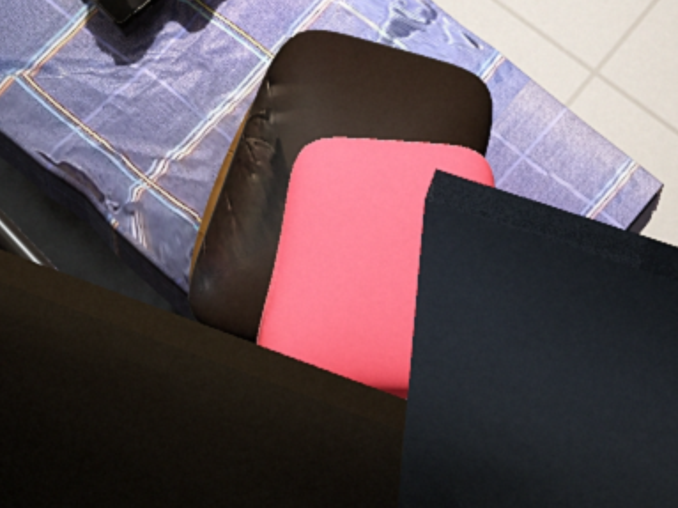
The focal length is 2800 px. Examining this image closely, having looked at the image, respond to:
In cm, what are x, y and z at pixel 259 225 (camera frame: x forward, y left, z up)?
(463.2, 13.2, 4.7)

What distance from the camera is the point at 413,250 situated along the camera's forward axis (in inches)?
176.27

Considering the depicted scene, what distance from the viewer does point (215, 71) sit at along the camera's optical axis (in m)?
4.92

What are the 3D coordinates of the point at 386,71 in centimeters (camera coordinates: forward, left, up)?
(474.6, -8.1, 30.9)

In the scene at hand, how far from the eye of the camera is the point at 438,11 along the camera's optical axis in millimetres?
4973

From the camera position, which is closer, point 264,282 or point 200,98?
point 264,282

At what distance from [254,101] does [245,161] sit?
12.2cm

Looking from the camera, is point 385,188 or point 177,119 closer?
point 385,188

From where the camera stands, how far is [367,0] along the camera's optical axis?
495.7 cm

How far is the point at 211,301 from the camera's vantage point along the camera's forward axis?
4605 mm

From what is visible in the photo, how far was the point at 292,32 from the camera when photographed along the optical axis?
4.95 metres

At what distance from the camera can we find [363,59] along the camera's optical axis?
475.8cm

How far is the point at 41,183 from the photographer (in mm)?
4961

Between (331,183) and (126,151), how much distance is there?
0.50 meters

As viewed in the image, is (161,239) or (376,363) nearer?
(376,363)

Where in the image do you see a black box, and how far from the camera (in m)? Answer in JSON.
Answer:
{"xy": [151, 7], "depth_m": 4.930}

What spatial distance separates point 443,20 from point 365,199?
0.58 meters

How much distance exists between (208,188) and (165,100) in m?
0.18
